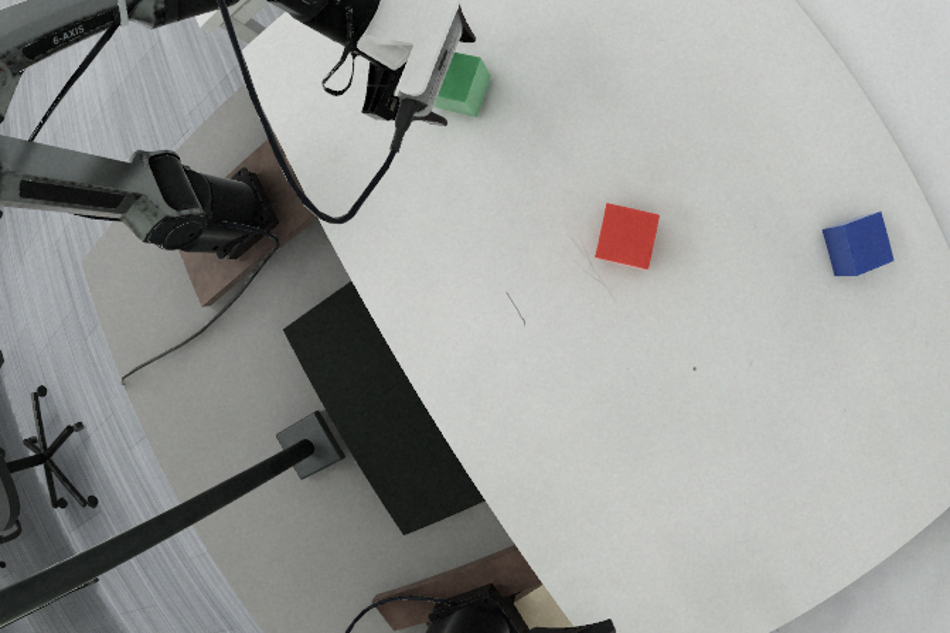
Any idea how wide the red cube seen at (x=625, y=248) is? about 49 millimetres
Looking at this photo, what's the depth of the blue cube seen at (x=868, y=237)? about 377 millimetres
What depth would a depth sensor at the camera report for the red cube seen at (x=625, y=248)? about 431 millimetres
